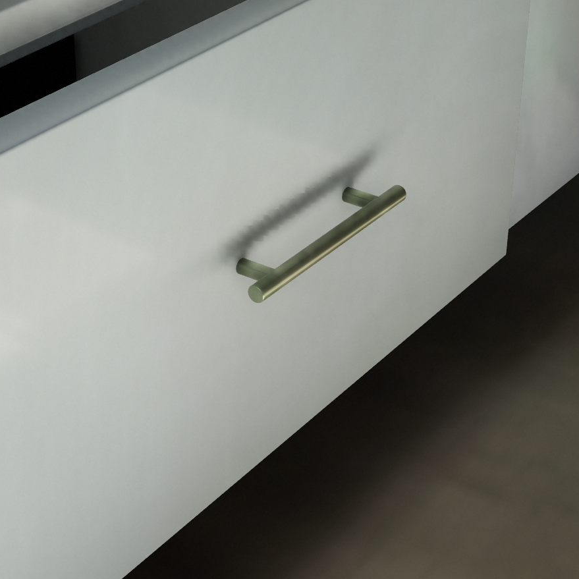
[INFO] point (251, 110) depth from viewpoint (cm): 74.6
[INFO] point (251, 110) distance from point (128, 259) (cm): 10.1
[INFO] point (12, 452) depth (cm): 67.0
[INFO] point (379, 179) depth value (cm): 87.6
[INFO] point (128, 259) observed depth (cm): 69.9
[INFO] point (190, 166) → point (99, 14) length (cm): 7.9
